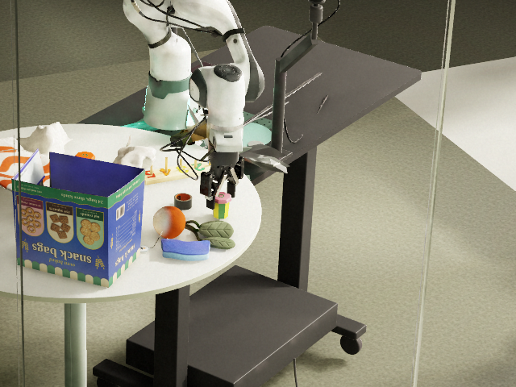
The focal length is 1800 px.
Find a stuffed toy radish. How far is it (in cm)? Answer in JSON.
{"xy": [222, 230], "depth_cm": 433.3}
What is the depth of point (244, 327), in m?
5.570
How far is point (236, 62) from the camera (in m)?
4.381
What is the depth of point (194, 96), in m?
4.332
